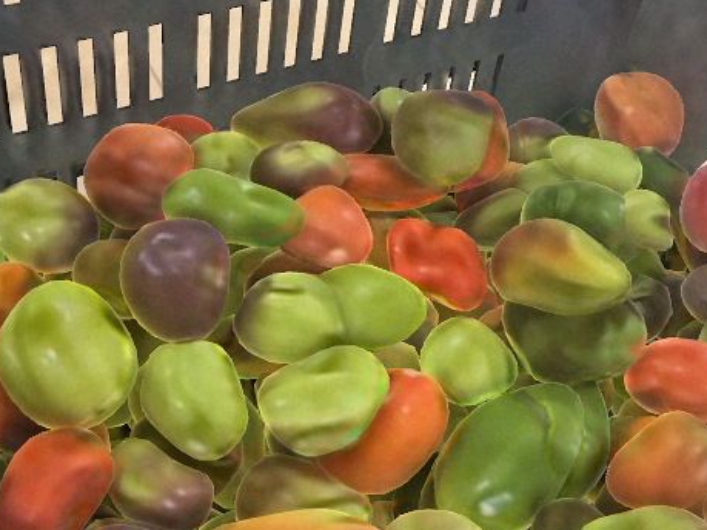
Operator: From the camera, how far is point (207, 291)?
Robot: 0.411 m
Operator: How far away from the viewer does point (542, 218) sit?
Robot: 0.481 m
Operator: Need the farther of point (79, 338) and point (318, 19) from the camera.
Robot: point (318, 19)
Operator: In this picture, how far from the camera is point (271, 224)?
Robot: 0.432 m
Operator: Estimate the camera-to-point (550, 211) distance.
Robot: 0.482 m
